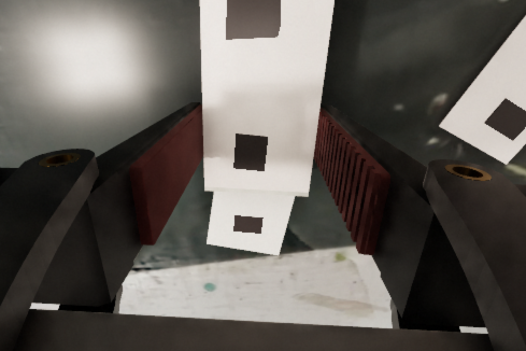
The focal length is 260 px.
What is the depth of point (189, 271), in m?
0.190
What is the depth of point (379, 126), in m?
0.147
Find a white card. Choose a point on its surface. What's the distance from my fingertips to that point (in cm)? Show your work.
Where the fingertips would meet: at (259, 126), depth ≈ 12.4 cm
White card: at (250, 23), depth ≈ 9.8 cm
Ahead = object depth - fingertip depth = 9.8 - 12.4 = -2.6 cm
Right of the fingertips ≈ -0.5 cm
Down from the fingertips ≈ -3.7 cm
Straight-line distance = sqrt(ahead^2 + right^2 + down^2) = sqrt((-2.6)^2 + (-0.5)^2 + (-3.7)^2) = 4.5 cm
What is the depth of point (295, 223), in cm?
17.2
